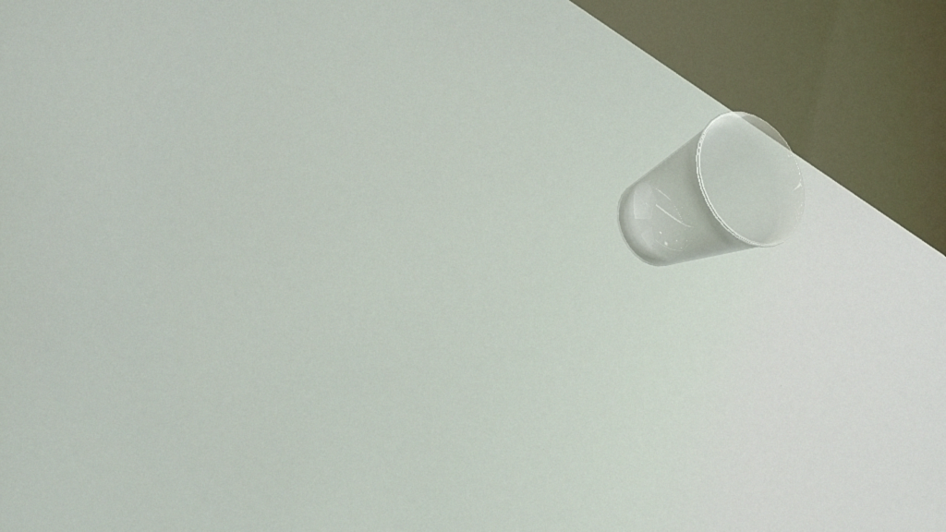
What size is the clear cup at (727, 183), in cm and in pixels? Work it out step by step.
Real size: about 12.8 cm
Endpoints: (618, 203), (800, 170)
Size in pixels = sqrt((800 - 618)^2 + (203 - 170)^2) = 185 px
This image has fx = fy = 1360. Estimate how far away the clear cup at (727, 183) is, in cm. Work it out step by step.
Depth = focal length * real size / size in pixels = 1360 * 12.8 / 185 = 94.1 cm
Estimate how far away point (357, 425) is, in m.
0.82
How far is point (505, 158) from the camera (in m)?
0.94
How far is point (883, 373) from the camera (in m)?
1.08
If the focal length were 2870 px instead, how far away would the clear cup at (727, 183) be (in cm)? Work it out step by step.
Depth = focal length * real size / size in pixels = 2870 * 12.8 / 185 = 198.6 cm
